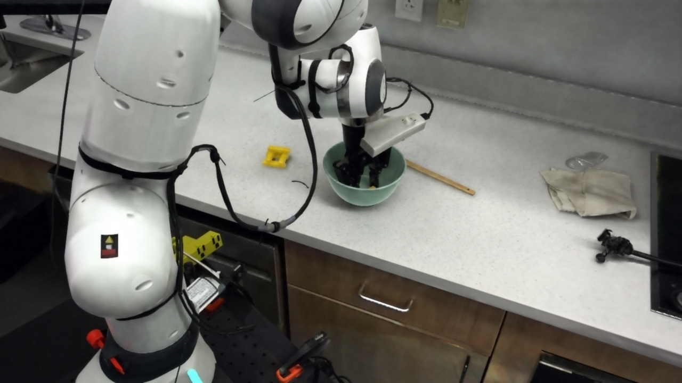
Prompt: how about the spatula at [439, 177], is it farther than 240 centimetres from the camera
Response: No.

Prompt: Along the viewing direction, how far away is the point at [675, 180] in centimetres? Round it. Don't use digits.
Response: One hundred twenty-four centimetres.

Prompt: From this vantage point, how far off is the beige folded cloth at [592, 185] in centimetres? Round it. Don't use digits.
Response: One hundred twenty centimetres.

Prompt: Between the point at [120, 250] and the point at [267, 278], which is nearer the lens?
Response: The point at [120, 250].

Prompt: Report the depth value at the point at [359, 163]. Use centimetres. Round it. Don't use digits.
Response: One hundred ten centimetres.

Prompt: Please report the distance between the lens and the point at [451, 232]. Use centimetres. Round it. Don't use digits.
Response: One hundred eleven centimetres.

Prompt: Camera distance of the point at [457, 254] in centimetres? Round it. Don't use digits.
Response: One hundred six centimetres.

